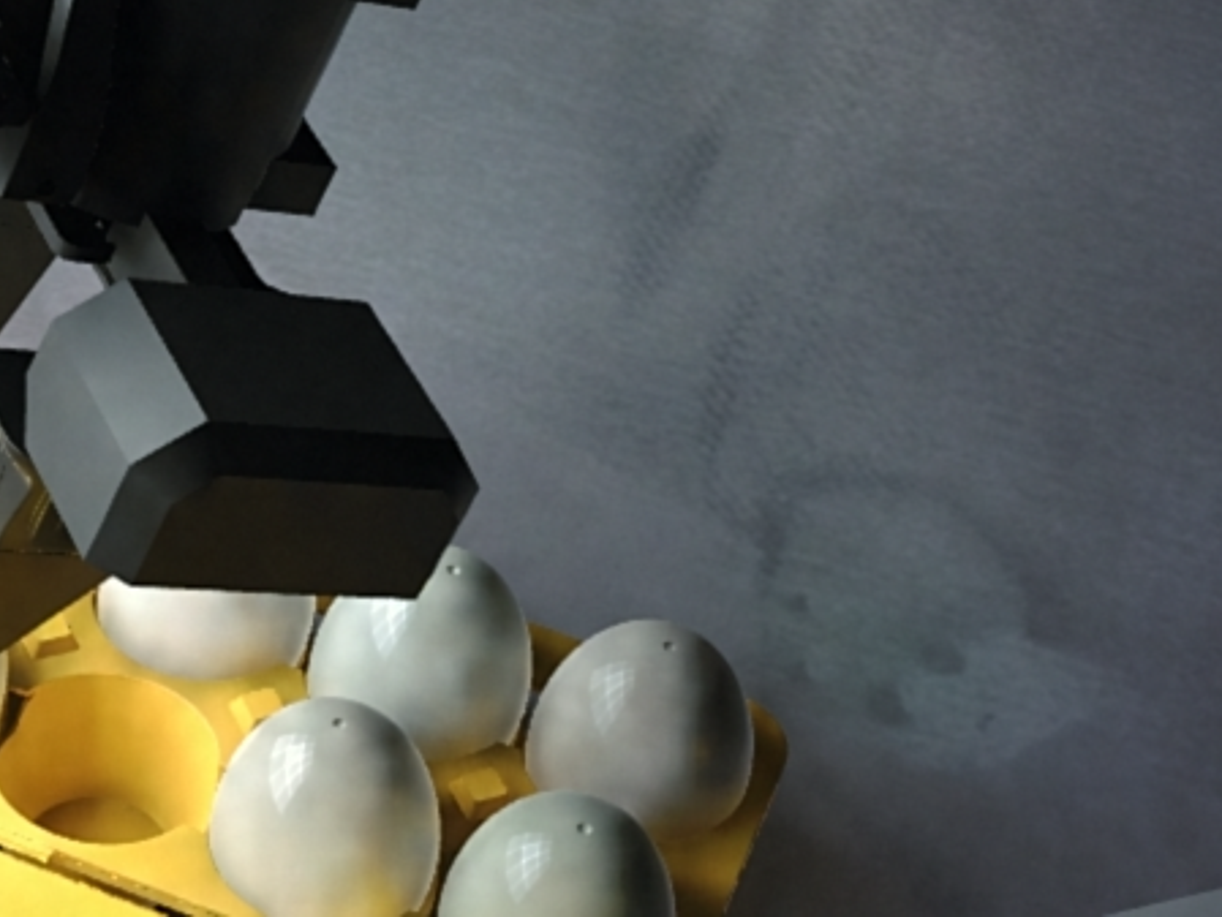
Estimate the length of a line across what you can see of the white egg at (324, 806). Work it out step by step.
Actual span ≈ 3.9 cm
Edge pixels: (212, 806), (437, 806)
Apparent span = 437 - 212 = 225 px
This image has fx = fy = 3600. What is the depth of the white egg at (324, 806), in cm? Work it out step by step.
Depth = focal length · actual span / apparent span = 3600 · 3.9 / 225 = 62.4 cm
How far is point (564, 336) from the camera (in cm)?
79.3
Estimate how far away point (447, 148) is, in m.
0.842
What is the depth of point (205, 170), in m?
0.566
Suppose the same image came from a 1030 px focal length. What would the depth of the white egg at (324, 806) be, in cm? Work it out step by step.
Depth = focal length · actual span / apparent span = 1030 · 3.9 / 225 = 17.9 cm
